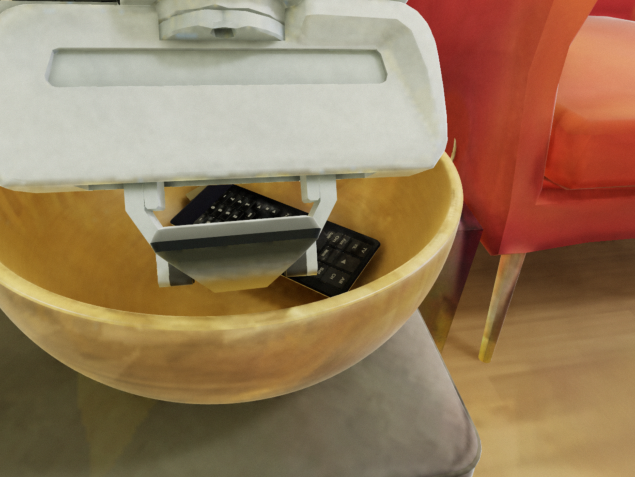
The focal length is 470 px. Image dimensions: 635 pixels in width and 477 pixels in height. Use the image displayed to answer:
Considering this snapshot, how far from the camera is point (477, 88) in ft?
2.175

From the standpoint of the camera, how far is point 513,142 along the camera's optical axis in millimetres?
619

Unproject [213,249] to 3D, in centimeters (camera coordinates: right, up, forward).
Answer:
(-2.9, -0.3, 12.8)

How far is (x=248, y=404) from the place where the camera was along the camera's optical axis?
0.949ft

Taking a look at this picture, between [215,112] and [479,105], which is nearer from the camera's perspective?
[215,112]

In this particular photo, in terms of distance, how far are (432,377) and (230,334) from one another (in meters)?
0.189

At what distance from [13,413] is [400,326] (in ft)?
0.762

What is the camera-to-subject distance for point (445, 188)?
277 millimetres

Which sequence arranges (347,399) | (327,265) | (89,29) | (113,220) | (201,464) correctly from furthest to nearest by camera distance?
(113,220)
(327,265)
(347,399)
(201,464)
(89,29)

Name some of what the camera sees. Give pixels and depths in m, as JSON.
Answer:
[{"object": "dark remote control", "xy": [239, 242], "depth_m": 0.127}]

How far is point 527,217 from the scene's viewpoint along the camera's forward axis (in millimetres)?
669

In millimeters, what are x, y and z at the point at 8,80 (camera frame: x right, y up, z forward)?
(-123, 63, 186)

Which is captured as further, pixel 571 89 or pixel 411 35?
pixel 571 89

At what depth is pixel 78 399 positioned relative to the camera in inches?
11.23

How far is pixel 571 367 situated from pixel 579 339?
0.085 m

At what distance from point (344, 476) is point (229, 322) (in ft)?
0.466

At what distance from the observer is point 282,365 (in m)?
0.193

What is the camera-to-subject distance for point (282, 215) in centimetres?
36.2
